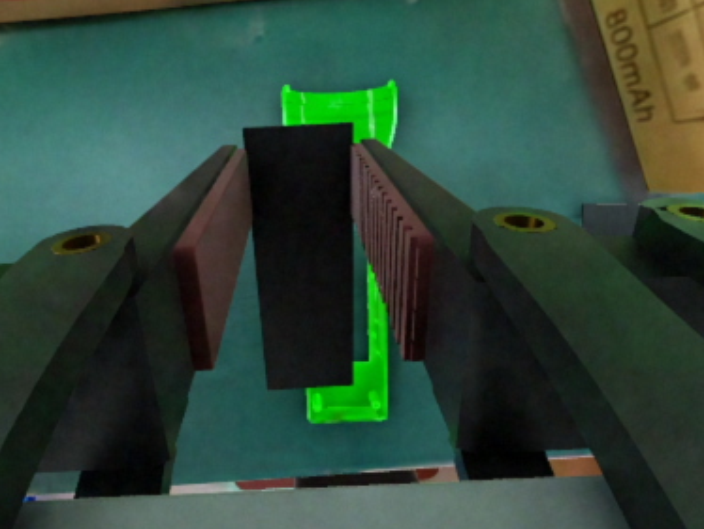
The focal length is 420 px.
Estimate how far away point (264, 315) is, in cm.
14.0
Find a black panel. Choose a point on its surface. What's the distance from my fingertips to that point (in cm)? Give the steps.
Where the fingertips would meet: pixel (300, 181), depth ≈ 12.4 cm
Black panel: pixel (300, 230), depth ≈ 12.9 cm
Ahead = object depth - fingertip depth = 12.9 - 12.4 = 0.5 cm
Right of the fingertips ≈ 0.0 cm
Down from the fingertips ≈ 1.4 cm
Straight-line distance = sqrt(ahead^2 + right^2 + down^2) = sqrt(0.5^2 + 0.0^2 + 1.4^2) = 1.5 cm
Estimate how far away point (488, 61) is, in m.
0.220
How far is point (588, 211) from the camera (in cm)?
22.3
